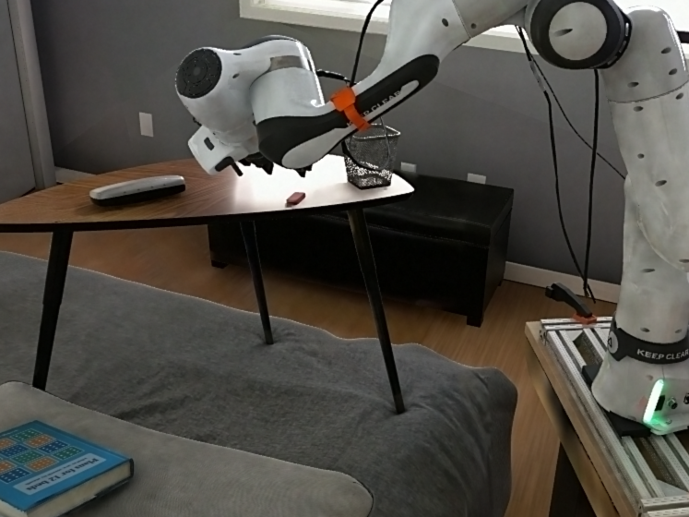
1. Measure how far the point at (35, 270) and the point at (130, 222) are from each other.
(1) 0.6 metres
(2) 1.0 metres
2
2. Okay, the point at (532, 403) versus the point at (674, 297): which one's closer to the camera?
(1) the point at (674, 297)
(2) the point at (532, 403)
1
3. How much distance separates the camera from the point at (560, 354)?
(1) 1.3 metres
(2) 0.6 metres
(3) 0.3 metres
1
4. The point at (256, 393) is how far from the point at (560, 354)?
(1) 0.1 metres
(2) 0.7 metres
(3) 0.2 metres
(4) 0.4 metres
2
